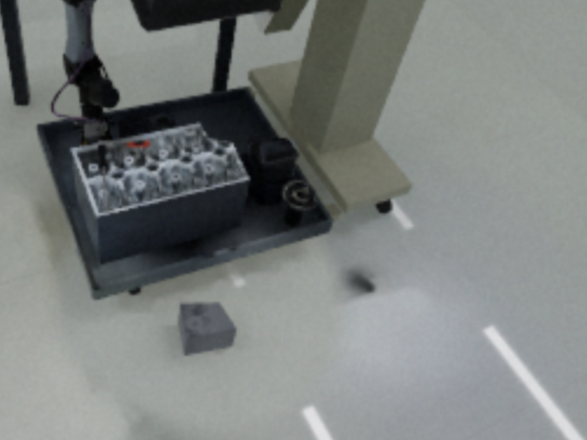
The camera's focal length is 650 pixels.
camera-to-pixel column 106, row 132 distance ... 1.69 m
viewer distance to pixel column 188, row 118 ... 1.96 m
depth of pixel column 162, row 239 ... 1.61 m
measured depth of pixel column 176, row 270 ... 1.57 m
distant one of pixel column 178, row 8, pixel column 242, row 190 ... Pixel column 242, row 190
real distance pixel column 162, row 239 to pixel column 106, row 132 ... 0.34 m
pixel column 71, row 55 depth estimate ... 1.56 m
